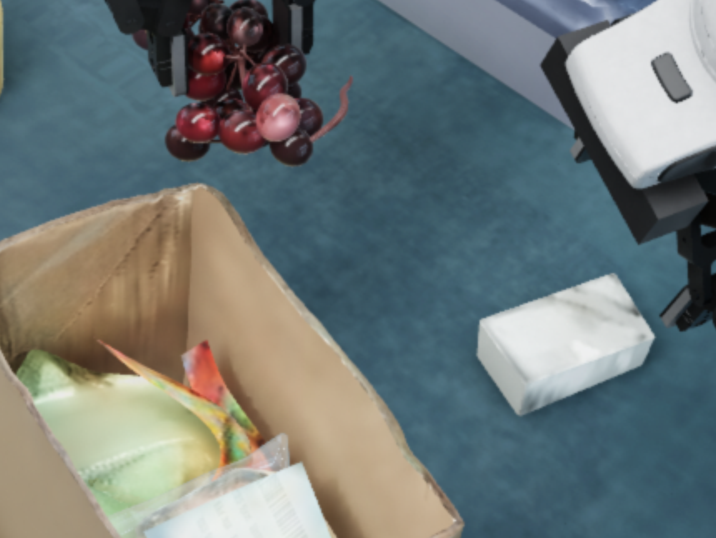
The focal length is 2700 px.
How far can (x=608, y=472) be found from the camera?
4.542 feet

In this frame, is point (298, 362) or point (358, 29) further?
point (358, 29)

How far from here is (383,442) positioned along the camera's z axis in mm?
1199

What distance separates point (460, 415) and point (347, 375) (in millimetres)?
200

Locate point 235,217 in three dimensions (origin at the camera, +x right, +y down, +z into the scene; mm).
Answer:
(-57, -24, 1256)

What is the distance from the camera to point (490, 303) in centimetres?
145.5

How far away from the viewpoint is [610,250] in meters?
1.49

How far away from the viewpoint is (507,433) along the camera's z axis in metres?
1.40

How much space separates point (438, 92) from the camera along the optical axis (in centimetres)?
156.1

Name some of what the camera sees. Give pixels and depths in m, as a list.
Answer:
- orange red ribbon (207,408): 1.280 m
- small white box (528,348): 1.398 m
- dark red grapes (290,134): 1.186 m

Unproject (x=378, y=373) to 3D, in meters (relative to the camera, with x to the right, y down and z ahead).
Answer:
(0.011, 0.055, 1.415)

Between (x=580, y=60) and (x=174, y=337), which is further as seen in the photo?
(x=174, y=337)

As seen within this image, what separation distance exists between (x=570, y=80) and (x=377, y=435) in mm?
187

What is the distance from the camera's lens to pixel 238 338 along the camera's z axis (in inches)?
50.90

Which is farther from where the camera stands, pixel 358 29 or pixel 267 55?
pixel 358 29

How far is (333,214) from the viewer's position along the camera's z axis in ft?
4.88

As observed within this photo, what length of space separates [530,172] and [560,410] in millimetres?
172

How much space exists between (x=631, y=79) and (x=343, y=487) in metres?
0.26
